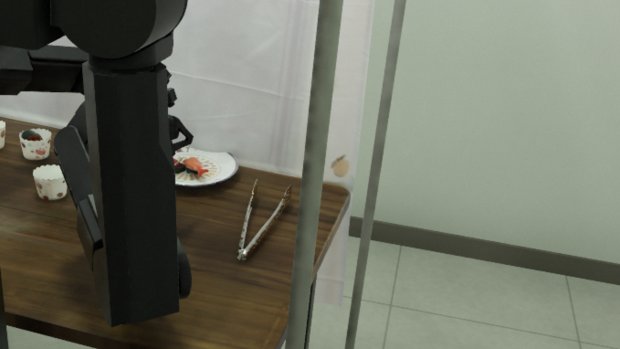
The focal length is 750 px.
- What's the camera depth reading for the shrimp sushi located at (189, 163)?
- 1.48 metres
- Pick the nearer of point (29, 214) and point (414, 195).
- point (29, 214)
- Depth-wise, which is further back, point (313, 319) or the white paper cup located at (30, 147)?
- point (313, 319)
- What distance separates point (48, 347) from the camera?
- 2.12 metres
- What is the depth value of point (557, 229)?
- 2.65 metres
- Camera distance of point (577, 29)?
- 2.35 metres
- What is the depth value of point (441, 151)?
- 2.61 metres
